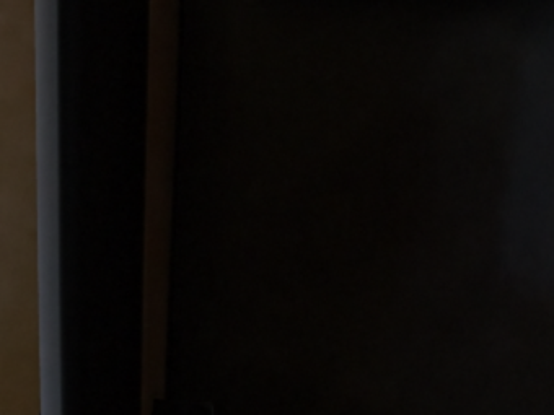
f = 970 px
The camera is separated from the surface at (532, 150) by 132 mm.
The distance between the lens and the surface at (479, 300) is 138 mm.
Along the depth axis, the surface at (268, 227) lies beyond the surface at (113, 318) by 56 mm.
The distance from the camera to the surface at (285, 399) is 136 mm.
The surface at (111, 170) sits 66 mm from the camera.
Along the camera's viewing axis, the surface at (445, 181) is 131 mm out.
